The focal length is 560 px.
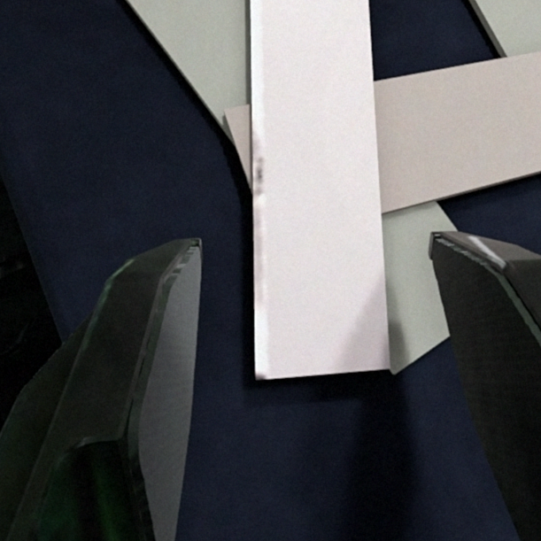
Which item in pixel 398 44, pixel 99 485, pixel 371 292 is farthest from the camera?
pixel 398 44

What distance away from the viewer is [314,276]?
0.121 m

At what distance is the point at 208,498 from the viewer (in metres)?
0.123

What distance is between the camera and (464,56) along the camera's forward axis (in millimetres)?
140

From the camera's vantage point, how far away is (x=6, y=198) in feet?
1.332

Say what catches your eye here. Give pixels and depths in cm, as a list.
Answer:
- long white strip (328, 154): 12.6 cm

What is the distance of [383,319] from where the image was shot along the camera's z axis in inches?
4.69

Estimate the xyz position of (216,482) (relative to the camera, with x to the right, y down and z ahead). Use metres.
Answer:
(-0.011, 0.043, 0.124)

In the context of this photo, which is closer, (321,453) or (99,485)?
(99,485)

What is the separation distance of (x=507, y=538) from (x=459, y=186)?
75 millimetres

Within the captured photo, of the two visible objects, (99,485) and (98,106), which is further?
(98,106)

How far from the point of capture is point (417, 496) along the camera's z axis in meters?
0.123

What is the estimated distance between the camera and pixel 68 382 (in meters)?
0.061

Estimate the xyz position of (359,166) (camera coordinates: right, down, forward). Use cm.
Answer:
(2.0, -2.4, 12.5)

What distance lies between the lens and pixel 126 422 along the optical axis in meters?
0.056

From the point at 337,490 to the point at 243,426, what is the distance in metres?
0.024

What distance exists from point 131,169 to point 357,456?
83 millimetres

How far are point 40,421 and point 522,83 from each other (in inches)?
4.98
